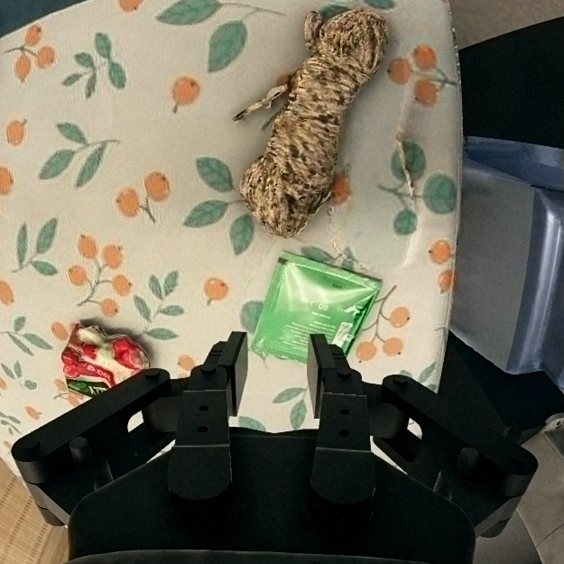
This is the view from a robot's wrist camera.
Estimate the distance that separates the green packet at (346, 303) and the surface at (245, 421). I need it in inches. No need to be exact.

7 inches

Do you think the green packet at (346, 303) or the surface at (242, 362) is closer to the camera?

the surface at (242, 362)

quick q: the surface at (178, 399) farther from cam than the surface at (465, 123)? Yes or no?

no

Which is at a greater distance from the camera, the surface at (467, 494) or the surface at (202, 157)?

the surface at (202, 157)

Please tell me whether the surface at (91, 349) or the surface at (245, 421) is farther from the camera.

the surface at (245, 421)

